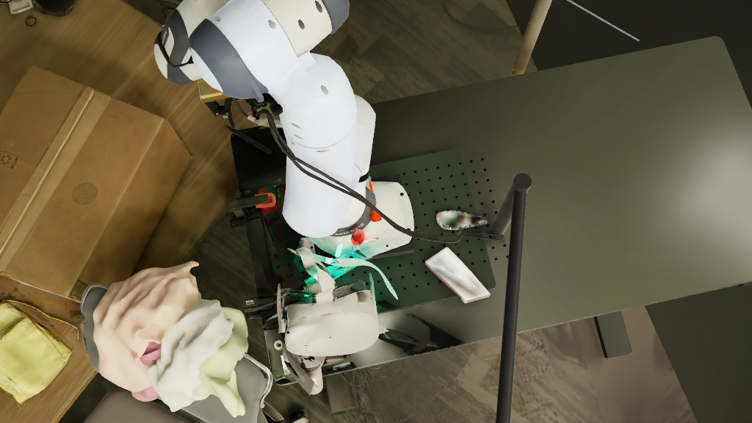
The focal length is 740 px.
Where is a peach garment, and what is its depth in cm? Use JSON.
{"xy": [146, 320], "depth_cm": 141.5}
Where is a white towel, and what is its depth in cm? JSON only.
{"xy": [197, 341], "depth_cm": 141.8}
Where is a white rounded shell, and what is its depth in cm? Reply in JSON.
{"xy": [321, 322], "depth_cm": 130.2}
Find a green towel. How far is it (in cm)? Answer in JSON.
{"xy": [217, 378], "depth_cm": 144.9}
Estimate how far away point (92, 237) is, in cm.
161.6
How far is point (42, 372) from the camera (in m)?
1.761
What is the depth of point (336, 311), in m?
1.306
